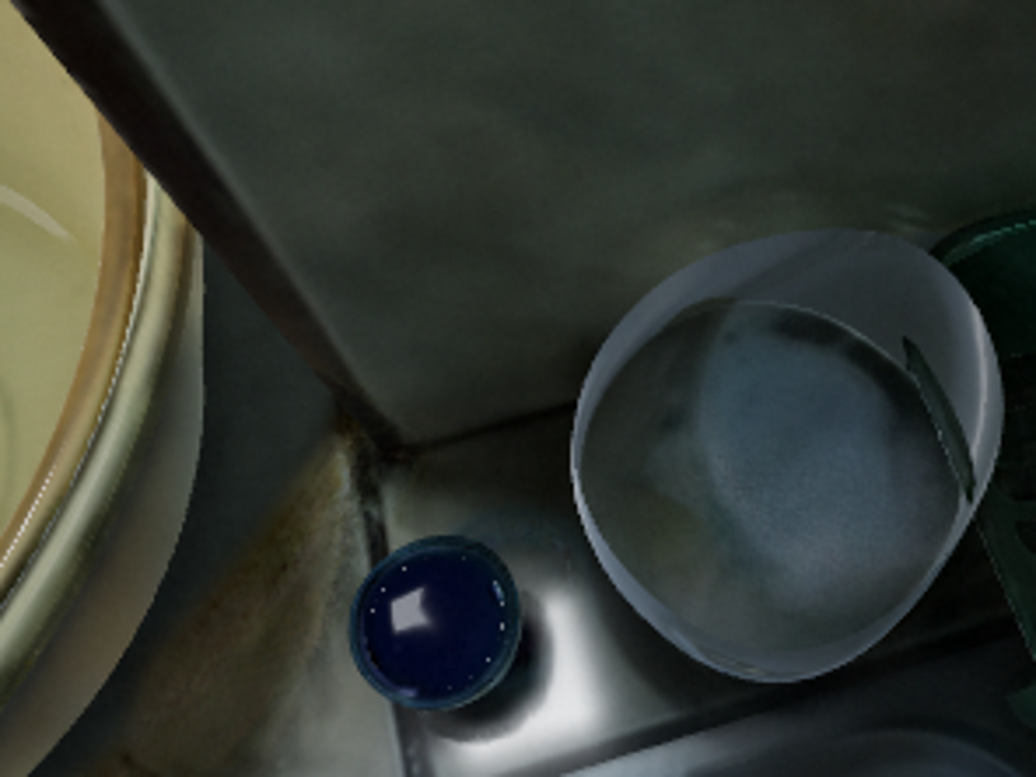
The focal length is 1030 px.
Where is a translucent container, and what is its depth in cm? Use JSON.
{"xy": [831, 516], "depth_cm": 26.5}
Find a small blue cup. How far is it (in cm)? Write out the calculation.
Position in the image: (453, 645)
Edges: (434, 535), (434, 709)
Size in the image = 709 - 535 = 174 px
Physical size ≈ 4.2 cm
Distance from the camera = focal length * physical size / size in the image = 1030 * 4.2 / 174 = 24.9 cm
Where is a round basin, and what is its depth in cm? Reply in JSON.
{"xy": [75, 568], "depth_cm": 18.4}
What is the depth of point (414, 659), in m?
0.253
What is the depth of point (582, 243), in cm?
24.1
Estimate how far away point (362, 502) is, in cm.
30.5
